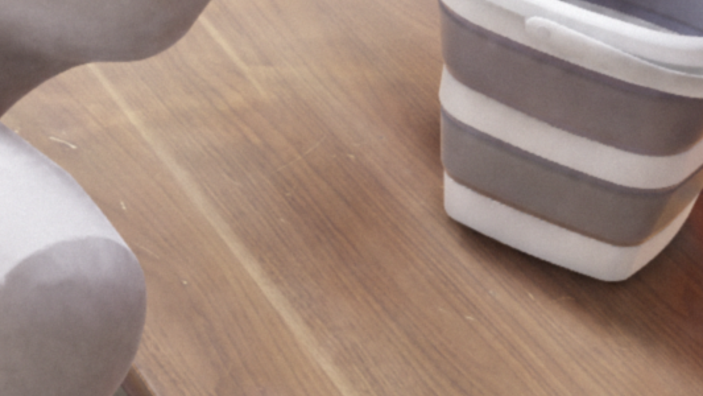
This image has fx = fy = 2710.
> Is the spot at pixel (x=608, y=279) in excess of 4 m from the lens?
nope
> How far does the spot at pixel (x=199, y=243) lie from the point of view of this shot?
1.72 m
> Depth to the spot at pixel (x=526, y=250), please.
1.77 m
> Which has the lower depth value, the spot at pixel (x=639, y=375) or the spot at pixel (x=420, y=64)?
the spot at pixel (x=639, y=375)
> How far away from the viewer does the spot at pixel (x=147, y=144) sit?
1.81 m
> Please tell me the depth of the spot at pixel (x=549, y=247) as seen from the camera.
1.75 m
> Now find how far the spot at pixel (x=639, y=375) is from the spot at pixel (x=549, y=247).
0.13 m
